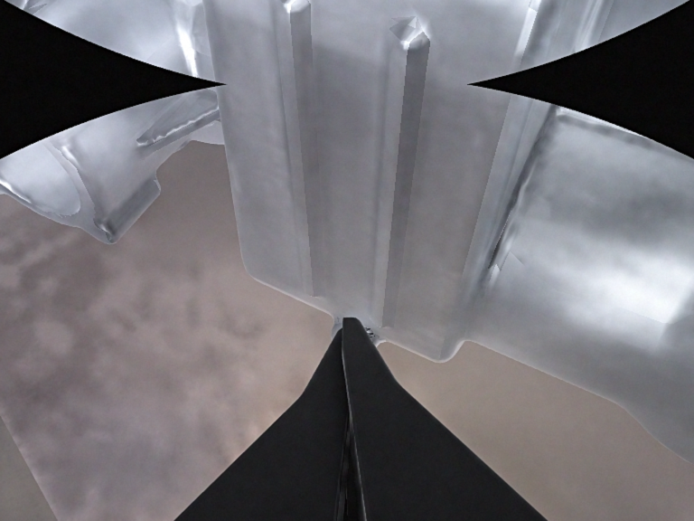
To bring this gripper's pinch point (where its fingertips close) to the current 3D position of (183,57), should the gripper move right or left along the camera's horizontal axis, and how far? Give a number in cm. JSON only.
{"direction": "left", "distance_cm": 6.5}

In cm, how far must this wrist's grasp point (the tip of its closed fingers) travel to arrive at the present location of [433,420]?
5.1

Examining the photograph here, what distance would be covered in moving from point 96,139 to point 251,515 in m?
0.19

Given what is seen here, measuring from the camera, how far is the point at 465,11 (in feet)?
0.40

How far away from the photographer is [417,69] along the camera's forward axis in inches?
5.18

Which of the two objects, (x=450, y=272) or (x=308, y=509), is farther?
(x=450, y=272)

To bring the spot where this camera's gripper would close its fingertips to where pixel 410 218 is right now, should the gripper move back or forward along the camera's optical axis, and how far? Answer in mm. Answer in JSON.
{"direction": "forward", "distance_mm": 40}

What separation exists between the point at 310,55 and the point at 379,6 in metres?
0.02

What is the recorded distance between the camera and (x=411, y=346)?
0.23 m

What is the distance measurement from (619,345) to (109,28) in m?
0.20

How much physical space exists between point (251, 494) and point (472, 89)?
0.09m

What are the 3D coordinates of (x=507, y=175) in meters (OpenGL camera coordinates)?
(0.038, 0.020, -0.150)

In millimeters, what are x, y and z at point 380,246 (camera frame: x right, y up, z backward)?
(10, 4, -185)

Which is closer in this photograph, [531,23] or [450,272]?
[531,23]

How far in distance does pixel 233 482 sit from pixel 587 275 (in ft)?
0.45

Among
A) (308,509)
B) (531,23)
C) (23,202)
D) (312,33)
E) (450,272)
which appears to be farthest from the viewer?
(23,202)

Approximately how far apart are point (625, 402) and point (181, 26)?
0.21 metres

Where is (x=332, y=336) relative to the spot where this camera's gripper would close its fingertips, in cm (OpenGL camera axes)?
(-0.6, -1.1, -10.9)

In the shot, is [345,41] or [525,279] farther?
[525,279]

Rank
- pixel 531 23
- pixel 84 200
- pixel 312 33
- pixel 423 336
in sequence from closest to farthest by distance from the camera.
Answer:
pixel 531 23 → pixel 312 33 → pixel 423 336 → pixel 84 200

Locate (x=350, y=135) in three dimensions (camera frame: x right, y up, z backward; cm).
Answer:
(0.1, 3.1, -15.9)

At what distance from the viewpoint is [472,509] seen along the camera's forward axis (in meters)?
0.06

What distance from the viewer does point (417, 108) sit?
0.14m

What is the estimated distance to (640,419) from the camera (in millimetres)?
214

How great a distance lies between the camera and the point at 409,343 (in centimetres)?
22.9

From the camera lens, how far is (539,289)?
187mm

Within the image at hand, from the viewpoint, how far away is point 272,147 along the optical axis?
0.18 meters
